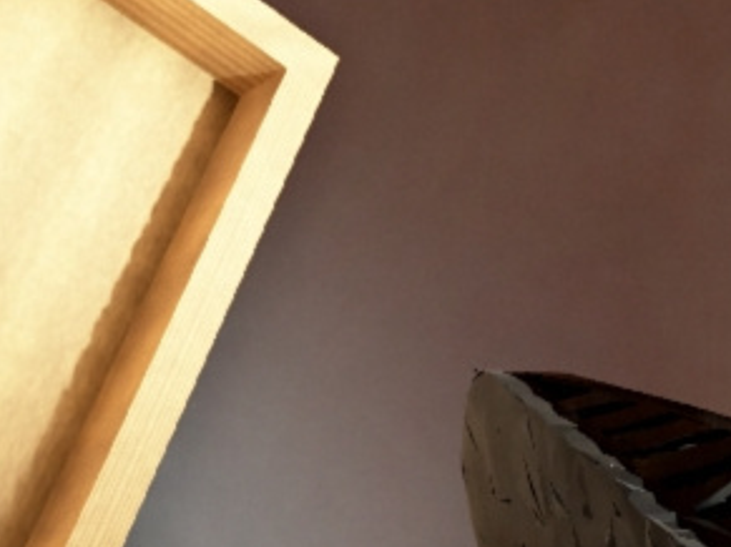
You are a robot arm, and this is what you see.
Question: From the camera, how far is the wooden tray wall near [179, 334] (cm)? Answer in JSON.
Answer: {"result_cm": 16.5}

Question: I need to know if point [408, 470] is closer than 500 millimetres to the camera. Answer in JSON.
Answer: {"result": true}

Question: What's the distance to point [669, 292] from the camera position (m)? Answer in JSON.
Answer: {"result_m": 0.270}

